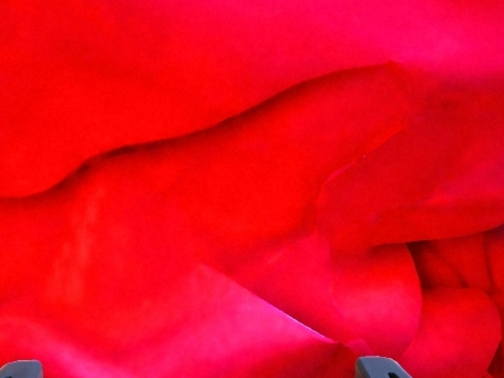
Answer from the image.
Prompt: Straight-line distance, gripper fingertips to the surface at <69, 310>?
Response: 35 mm

